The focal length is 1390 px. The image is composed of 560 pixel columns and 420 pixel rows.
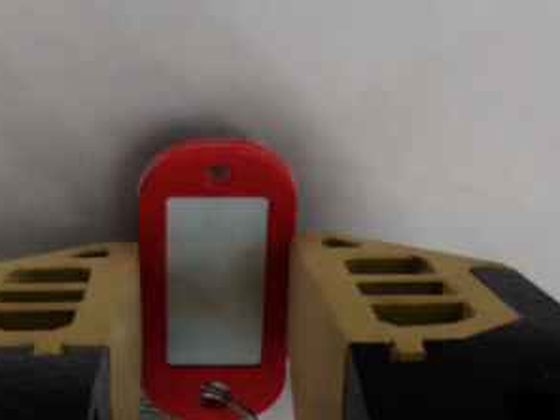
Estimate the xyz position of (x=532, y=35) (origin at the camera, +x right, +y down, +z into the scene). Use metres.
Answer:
(0.034, -0.024, 0.189)

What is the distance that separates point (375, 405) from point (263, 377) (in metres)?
0.077

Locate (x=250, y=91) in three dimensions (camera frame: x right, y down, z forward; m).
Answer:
(-0.004, -0.016, 0.193)

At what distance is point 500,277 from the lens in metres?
0.168

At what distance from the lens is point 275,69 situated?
0.191m

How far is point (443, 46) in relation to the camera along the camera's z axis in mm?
190

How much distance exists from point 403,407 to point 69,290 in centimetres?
5.1

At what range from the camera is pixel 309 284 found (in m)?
0.171

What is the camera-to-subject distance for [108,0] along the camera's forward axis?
18.2 cm

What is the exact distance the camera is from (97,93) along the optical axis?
7.54 inches

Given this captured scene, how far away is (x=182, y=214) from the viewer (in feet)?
0.621

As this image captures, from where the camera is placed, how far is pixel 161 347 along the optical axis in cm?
20.2

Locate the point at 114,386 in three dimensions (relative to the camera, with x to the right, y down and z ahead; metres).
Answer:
(-0.017, 0.019, 0.146)

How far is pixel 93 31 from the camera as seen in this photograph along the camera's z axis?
0.606 feet
